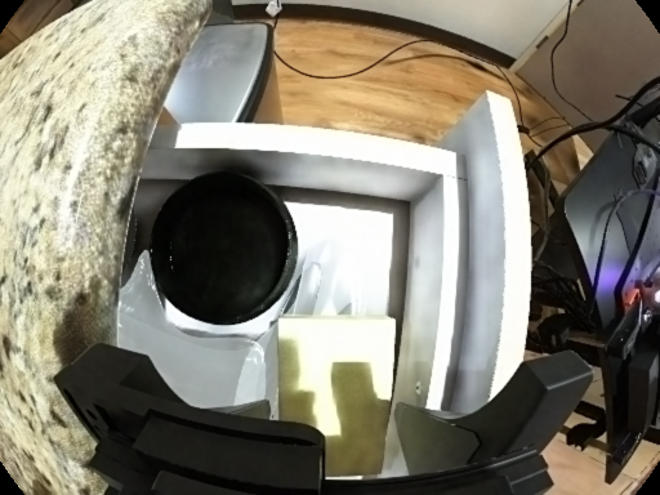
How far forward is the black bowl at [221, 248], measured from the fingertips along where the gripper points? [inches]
2.2 inches forward.
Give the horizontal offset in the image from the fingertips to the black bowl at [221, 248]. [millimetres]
Roughly 75 millimetres to the left for the black bowl at [221, 248].
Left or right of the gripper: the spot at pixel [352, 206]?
Right, no doubt.
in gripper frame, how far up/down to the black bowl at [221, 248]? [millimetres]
The up/down move of the end effector in its own frame that lines it up with the black bowl at [221, 248] is 81 millimetres up.
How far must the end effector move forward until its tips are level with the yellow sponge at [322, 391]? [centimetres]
It's 0.6 centimetres.
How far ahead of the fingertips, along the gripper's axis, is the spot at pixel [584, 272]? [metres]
About 0.074 metres.
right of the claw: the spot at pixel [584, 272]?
Yep.
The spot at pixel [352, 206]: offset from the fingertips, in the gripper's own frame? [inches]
In gripper coordinates, the offset from the fingertips to the spot at pixel [352, 206] is 0.5 inches to the right, 4.1 inches up and 3.1 inches forward.
